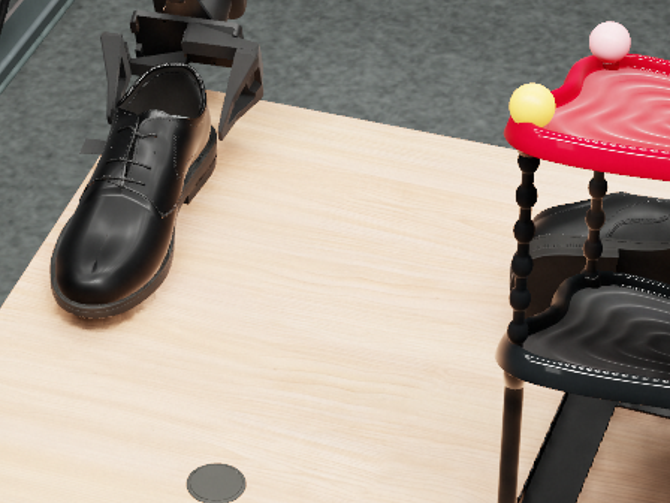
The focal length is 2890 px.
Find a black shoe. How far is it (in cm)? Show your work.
Position in the image: (166, 108)
Endpoints: (92, 172), (179, 211)
Size in the image = √((179 − 92)² + (211 − 172)²) = 95 px
True size ≈ 8.2 cm
Depth = focal length × true size ÷ size in the image = 2890 × 8.2 ÷ 95 = 249.5 cm
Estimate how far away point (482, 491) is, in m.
2.269
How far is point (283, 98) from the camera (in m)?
3.923
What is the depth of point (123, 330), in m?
2.435
